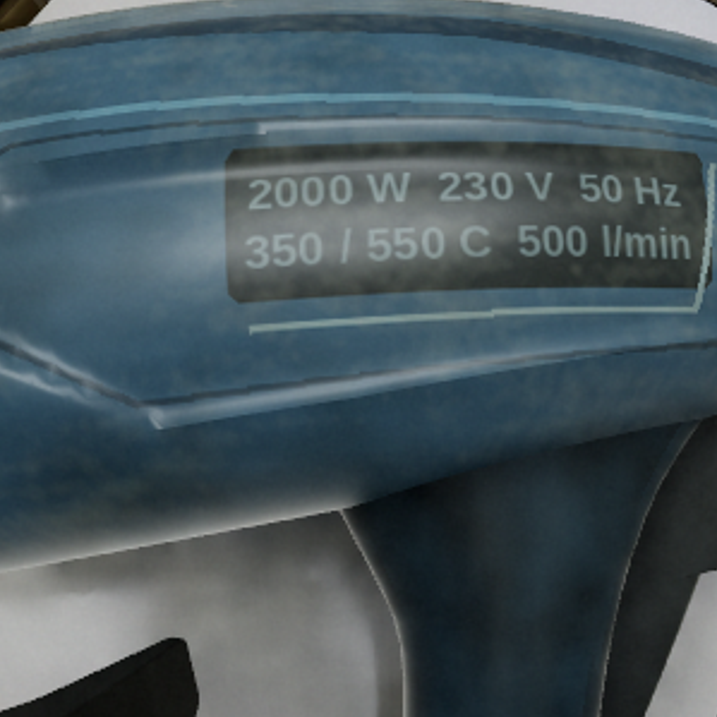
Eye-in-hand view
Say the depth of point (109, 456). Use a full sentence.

Seen from the camera, point (109, 456) lies at a depth of 0.081 m.

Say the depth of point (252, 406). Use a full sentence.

Seen from the camera, point (252, 406) lies at a depth of 0.082 m.

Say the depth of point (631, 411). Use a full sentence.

Seen from the camera, point (631, 411) lies at a depth of 0.093 m.

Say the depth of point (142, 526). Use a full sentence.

Seen from the camera, point (142, 526) lies at a depth of 0.093 m.

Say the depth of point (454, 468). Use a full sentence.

Seen from the camera, point (454, 468) lies at a depth of 0.097 m.

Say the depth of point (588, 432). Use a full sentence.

Seen from the camera, point (588, 432) lies at a depth of 0.096 m.

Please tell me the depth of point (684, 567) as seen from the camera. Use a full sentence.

From the lens, point (684, 567) is about 0.108 m away.

